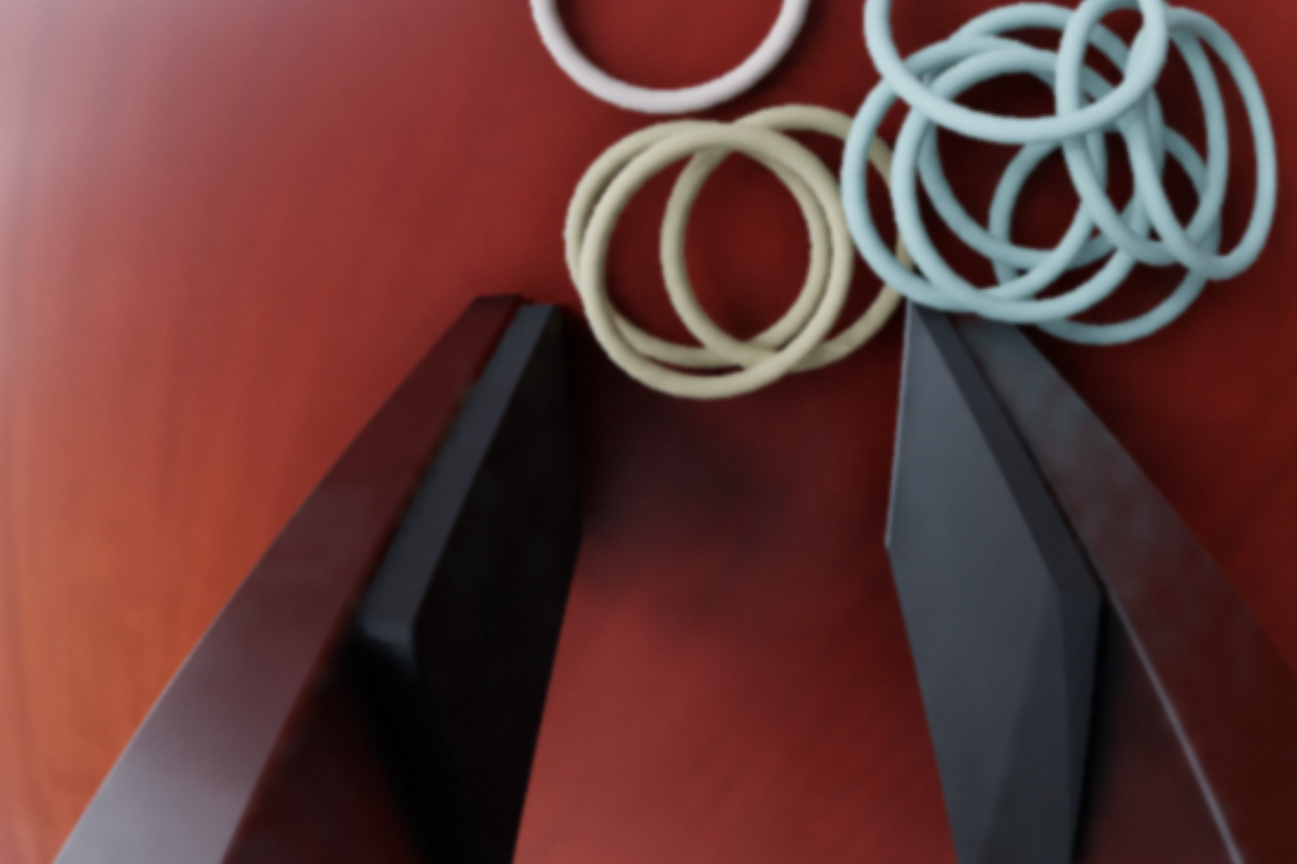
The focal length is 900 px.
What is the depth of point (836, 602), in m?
0.088
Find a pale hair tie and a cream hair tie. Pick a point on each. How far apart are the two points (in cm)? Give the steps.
Pale hair tie: pixel (652, 98), depth ≈ 6.0 cm
Cream hair tie: pixel (640, 166), depth ≈ 5.7 cm
Difference across the image ≈ 0.7 cm
Depth difference = 6.0 - 5.7 = 0.3 cm
Distance = √(difference across the image² + depth difference²) = √(0.7² + 0.3²) = 0.8 cm
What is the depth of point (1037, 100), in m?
0.060
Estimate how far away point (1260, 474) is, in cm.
7.8
